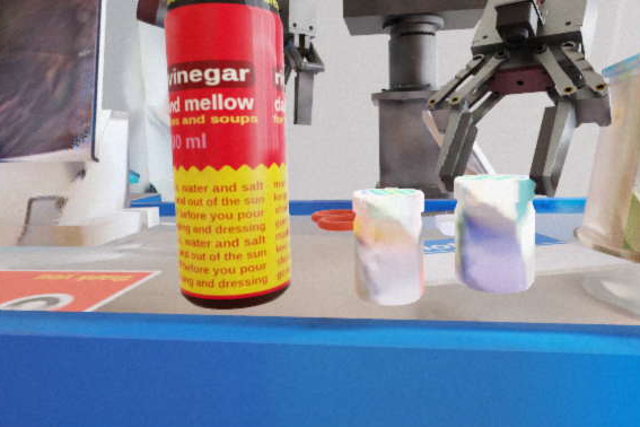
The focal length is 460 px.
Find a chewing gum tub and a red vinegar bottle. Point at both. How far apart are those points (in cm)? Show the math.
Chewing gum tub: pixel (485, 229), depth ≈ 29.1 cm
Red vinegar bottle: pixel (243, 223), depth ≈ 31.4 cm
Gap in the image plane ≈ 15.7 cm
Depth gap = 31.4 − 29.1 = 2.3 cm
Straight-line distance = √(gap in the image plane² + depth gap²) = √(15.7² + 2.3²) = 15.9 cm
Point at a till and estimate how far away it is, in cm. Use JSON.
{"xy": [43, 31], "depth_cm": 59.3}
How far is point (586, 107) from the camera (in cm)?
30.5
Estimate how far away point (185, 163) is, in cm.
31.5
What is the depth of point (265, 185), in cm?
32.1
